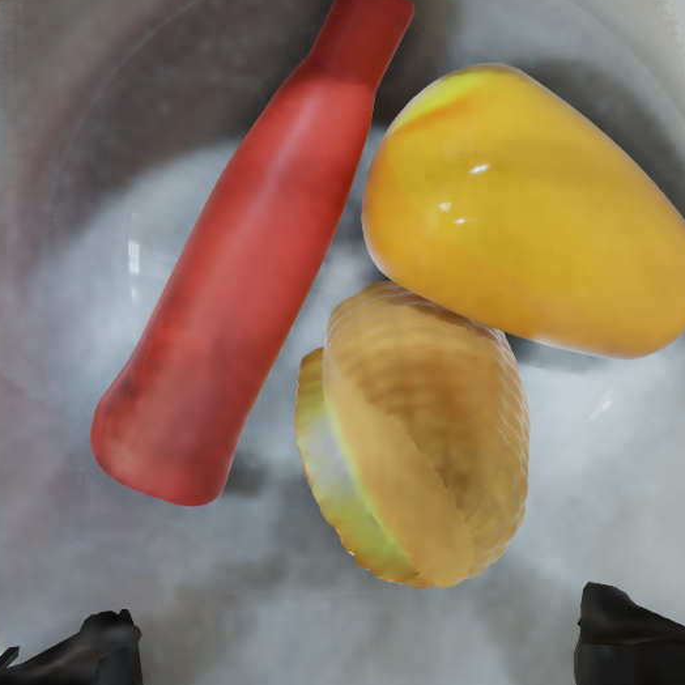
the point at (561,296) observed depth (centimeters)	10.0
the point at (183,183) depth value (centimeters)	12.5
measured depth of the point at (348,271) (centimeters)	13.1
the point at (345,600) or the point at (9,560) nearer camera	point at (9,560)
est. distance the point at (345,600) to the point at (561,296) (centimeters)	7.1
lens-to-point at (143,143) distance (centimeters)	12.2
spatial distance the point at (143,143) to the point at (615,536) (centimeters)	10.0
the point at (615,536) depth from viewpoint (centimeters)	12.7
